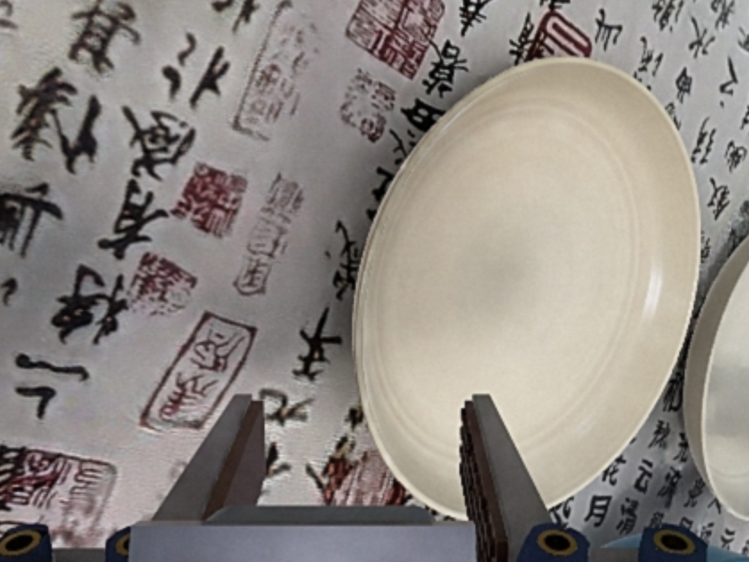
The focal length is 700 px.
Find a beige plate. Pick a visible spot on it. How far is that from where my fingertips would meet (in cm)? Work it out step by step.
Where the fingertips would meet: at (362, 432), depth: about 17.4 cm
Beige plate: at (535, 190), depth: about 30.5 cm
Ahead = object depth - fingertip depth = 30.5 - 17.4 = 13.1 cm
Right of the fingertips: about 7.0 cm
Down from the fingertips: about -6.2 cm
Distance = sqrt(ahead^2 + right^2 + down^2) = sqrt(13.1^2 + 7.0^2 + (-6.2)^2) = 16.1 cm
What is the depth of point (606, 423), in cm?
33.6
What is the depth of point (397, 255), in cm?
26.9
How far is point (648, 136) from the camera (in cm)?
32.1
